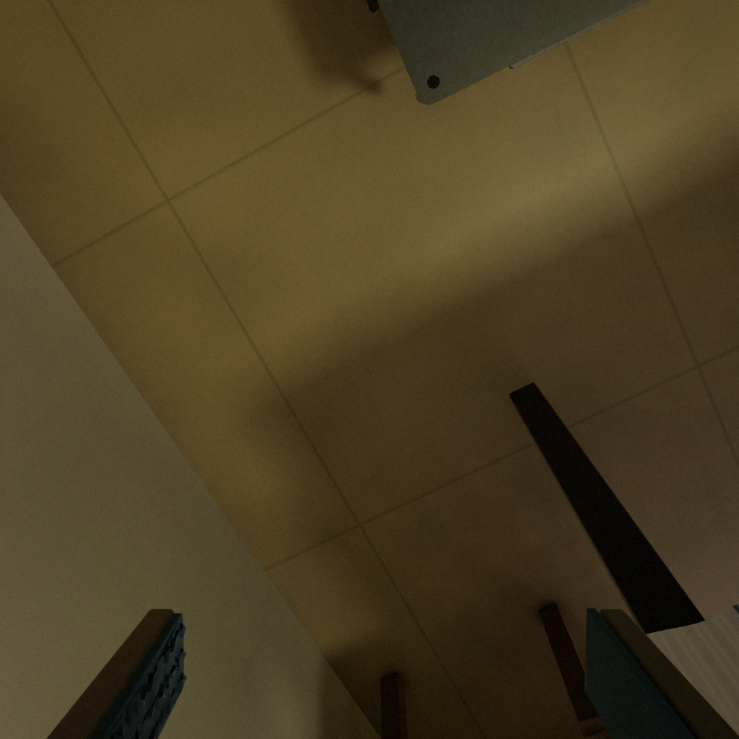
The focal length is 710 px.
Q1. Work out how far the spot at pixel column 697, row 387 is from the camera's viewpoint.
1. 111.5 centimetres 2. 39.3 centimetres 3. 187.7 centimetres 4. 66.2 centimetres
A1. 1. 111.5 centimetres

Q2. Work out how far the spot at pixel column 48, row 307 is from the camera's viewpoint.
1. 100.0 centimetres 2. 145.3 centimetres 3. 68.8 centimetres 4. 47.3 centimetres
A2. 1. 100.0 centimetres

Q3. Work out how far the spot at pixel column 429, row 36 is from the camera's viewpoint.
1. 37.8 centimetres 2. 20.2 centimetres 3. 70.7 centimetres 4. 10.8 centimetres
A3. 3. 70.7 centimetres

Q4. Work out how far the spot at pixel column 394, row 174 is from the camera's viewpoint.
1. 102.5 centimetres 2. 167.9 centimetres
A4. 1. 102.5 centimetres

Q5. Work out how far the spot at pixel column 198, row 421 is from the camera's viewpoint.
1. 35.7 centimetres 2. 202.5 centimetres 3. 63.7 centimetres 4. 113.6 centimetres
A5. 4. 113.6 centimetres

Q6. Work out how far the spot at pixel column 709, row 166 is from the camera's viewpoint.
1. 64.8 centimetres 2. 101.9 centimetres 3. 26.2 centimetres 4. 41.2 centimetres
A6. 2. 101.9 centimetres

